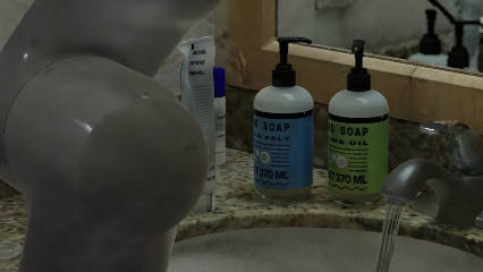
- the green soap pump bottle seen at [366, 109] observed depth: 7.1 feet
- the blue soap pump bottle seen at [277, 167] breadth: 0.2 feet
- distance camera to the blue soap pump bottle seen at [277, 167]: 7.2 feet
